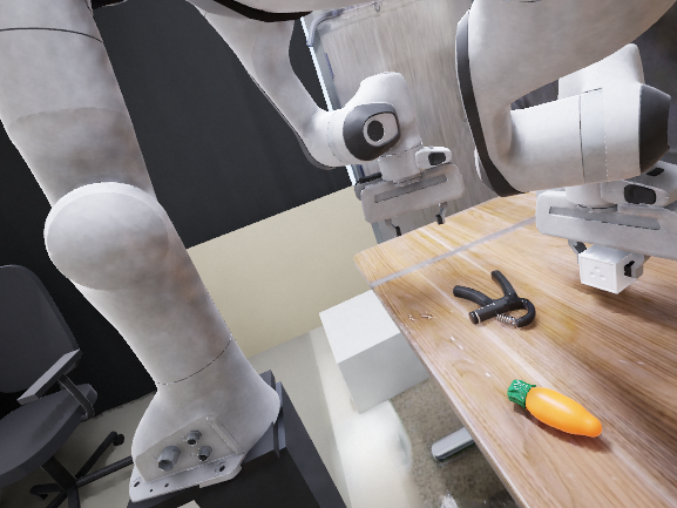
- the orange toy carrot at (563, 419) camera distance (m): 0.36
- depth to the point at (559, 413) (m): 0.36
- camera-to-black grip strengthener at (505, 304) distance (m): 0.56
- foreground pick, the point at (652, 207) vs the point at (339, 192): point at (652, 207)
